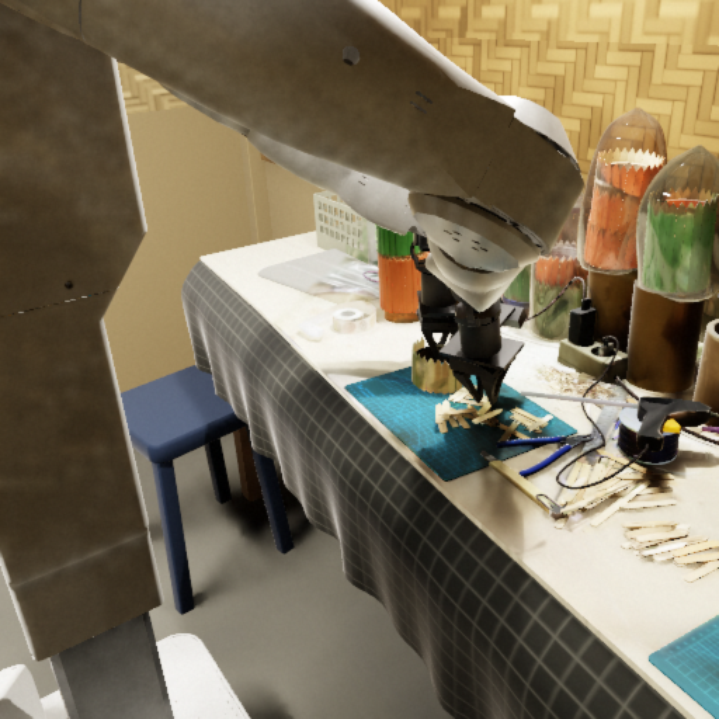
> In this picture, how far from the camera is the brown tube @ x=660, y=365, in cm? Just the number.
112.2
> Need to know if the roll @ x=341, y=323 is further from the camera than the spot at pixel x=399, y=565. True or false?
True
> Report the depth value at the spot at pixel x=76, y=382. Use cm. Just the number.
73.8
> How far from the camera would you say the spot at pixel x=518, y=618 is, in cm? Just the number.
80.0
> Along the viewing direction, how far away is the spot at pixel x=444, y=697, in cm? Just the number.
95.9
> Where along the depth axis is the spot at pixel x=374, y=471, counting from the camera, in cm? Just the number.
106.1
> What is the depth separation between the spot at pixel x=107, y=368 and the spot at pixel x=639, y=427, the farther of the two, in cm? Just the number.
22.2
